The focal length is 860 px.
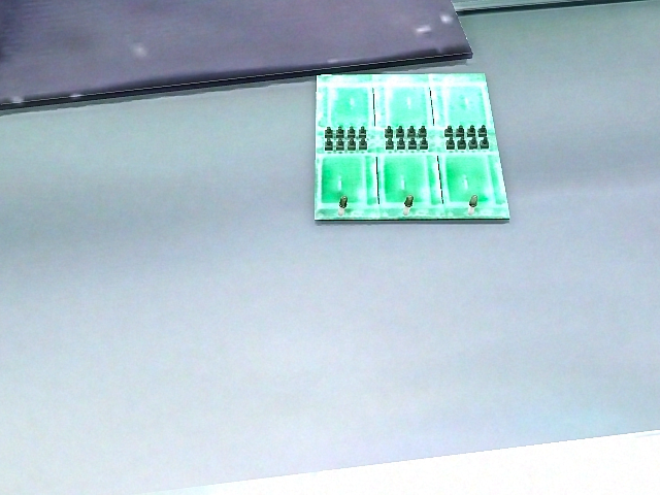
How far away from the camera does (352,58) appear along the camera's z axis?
27.59 inches

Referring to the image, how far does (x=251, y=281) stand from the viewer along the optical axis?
573 millimetres

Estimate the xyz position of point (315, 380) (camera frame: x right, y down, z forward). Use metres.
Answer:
(-0.009, 0.081, 0.524)

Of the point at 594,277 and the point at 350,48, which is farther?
the point at 350,48

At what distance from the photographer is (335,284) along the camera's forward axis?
0.57 meters

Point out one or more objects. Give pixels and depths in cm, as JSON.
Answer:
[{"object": "green board", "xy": [399, 103], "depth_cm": 67.5}]

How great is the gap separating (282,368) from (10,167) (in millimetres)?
275

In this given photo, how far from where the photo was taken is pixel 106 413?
512mm

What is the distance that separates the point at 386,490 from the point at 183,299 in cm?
18.7

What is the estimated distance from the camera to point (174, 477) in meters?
0.48

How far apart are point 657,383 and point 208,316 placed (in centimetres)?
28.3

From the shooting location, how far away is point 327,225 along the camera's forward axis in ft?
1.98

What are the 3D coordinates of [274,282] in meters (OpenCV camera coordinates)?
(-0.037, 0.023, 0.572)

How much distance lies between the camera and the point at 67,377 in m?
0.53

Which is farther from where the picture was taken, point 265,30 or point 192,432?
point 265,30

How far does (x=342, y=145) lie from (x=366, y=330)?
16.0 cm

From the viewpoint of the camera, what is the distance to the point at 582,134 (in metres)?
0.66

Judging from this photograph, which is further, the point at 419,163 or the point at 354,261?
the point at 419,163
